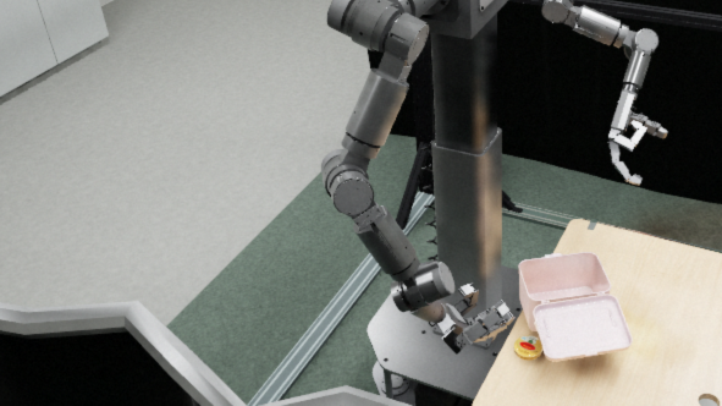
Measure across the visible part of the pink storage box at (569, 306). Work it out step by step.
Physical span: about 22.3 cm
Edge pixels: (526, 321), (609, 293)
Span in pixels = sqrt((609 - 526)^2 + (321 - 293)^2) = 88 px
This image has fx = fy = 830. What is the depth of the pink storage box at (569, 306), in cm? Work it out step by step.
Depth = focal length * physical span / span in pixels = 830 * 22.3 / 88 = 210.3 cm
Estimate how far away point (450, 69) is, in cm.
189.3
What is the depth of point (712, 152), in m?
3.318
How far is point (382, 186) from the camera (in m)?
3.668
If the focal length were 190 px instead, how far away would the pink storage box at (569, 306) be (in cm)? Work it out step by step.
Depth = focal length * physical span / span in pixels = 190 * 22.3 / 88 = 48.1 cm
